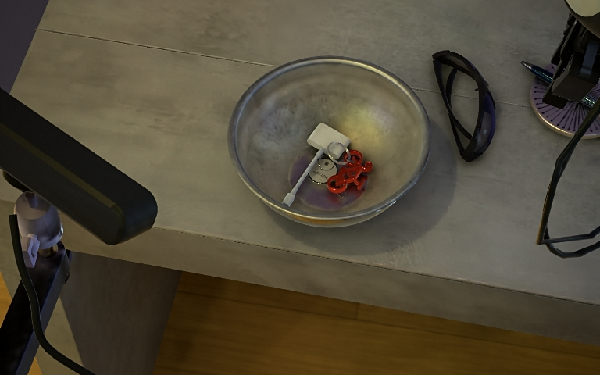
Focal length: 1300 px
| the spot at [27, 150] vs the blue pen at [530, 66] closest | The spot at [27, 150]. |
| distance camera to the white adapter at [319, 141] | 4.4 feet. |
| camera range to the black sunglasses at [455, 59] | 4.6 feet. |
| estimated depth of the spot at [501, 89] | 4.5 feet. |
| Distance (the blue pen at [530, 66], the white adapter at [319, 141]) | 0.8 feet. |
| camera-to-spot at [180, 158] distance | 4.4 feet. |
